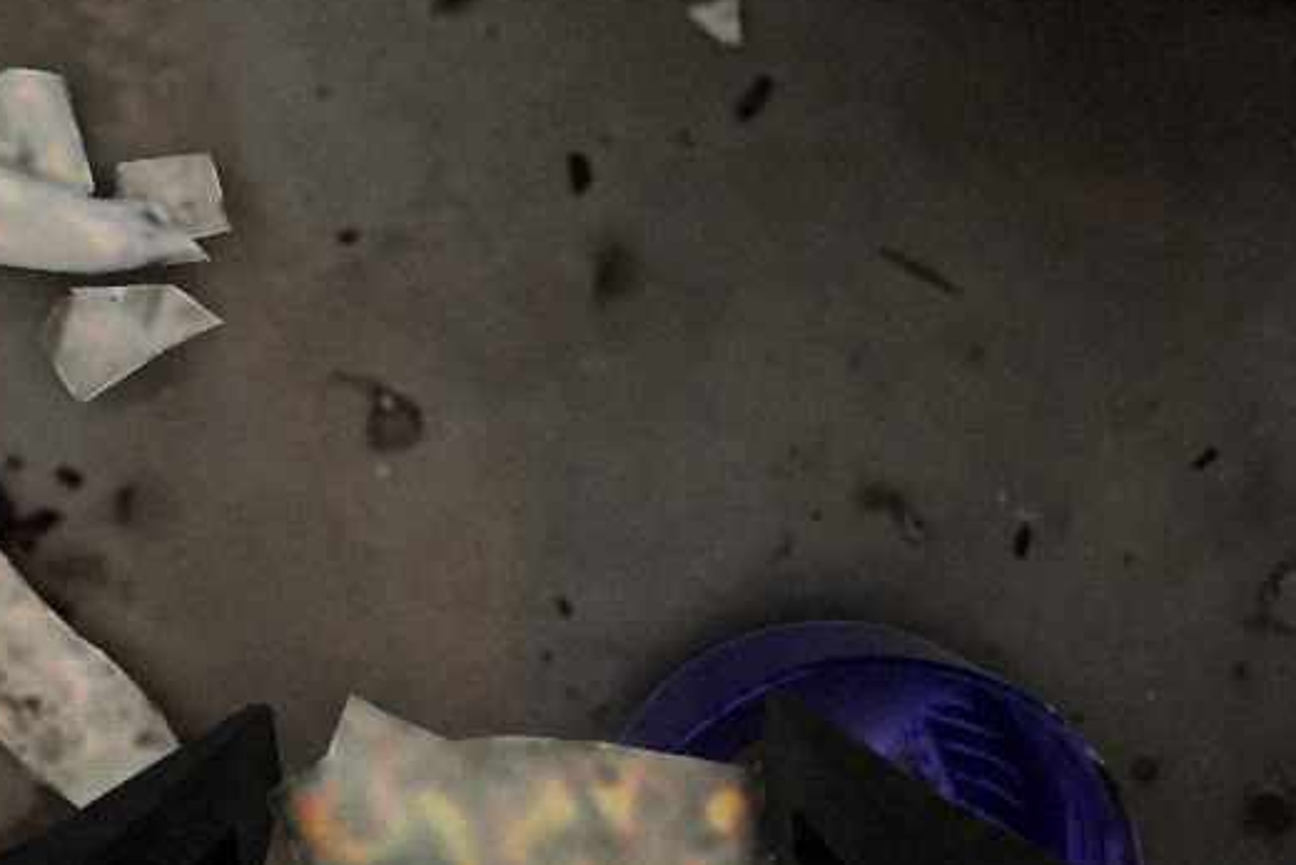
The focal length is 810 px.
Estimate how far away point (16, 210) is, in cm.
15.1
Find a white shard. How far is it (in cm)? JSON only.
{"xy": [48, 153], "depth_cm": 15.3}
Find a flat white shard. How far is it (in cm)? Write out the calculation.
Position in the image: (110, 325)
Edge pixels: (50, 360), (176, 287)
Size in the image = sqrt((176 - 50)^2 + (360 - 287)^2) = 146 px
True size: about 2.7 cm
Depth = focal length * true size / size in the image = 810 * 2.7 / 146 = 15.0 cm
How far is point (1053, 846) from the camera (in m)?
0.17
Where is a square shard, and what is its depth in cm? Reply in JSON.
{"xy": [188, 175], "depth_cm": 15.5}
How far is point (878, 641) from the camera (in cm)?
15.1
